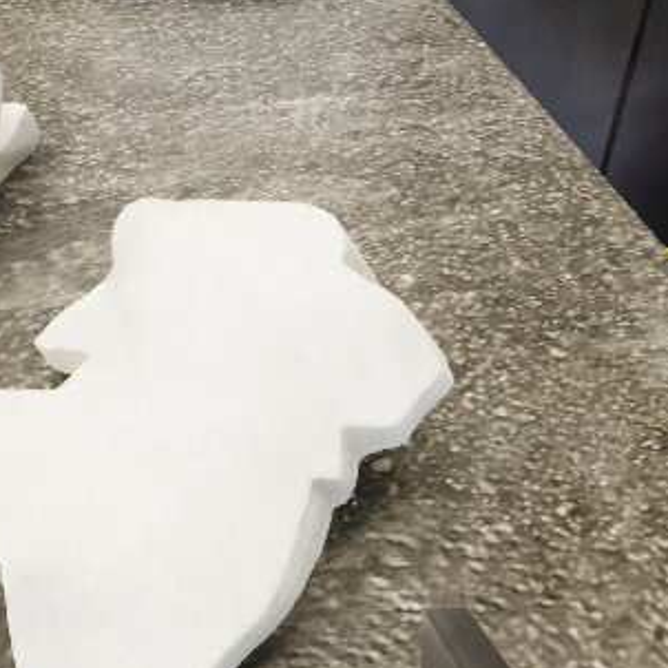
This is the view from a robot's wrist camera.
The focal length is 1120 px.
- How far is it from the surface at (399, 529) over to the white crumpled paper at (182, 363)?
[a] 14 cm
[b] 8 cm
- [b]
- What's the depth of the surface at (399, 529) in this frame?
[a] 46 cm
[b] 77 cm
[c] 28 cm
[d] 17 cm
- [c]
- Tell me the distance between the camera and the white crumpled paper at (182, 363).
[a] 22 cm
[b] 46 cm
[c] 11 cm
[d] 5 cm
- [a]
- Work out which of the surface at (405, 275) and the surface at (346, 458) is closer to the camera.
[a] the surface at (346, 458)
[b] the surface at (405, 275)
- [a]
- From the surface at (346, 458), how far is the surface at (158, 538)? No need to be exact.
- 4 cm
